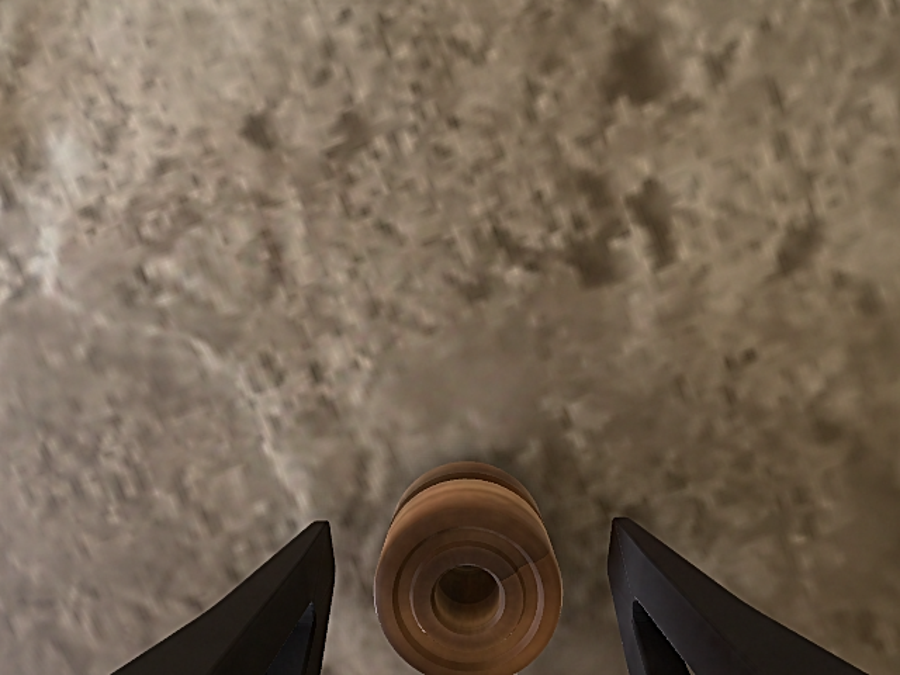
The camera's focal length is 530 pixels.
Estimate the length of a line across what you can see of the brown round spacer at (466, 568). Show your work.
True span ≈ 3.2 cm
Opposite edges: (376, 568), (559, 568)
Span in the image = 559 - 376 = 183 px
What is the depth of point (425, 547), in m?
0.092
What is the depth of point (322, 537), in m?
0.098
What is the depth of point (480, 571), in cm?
11.1
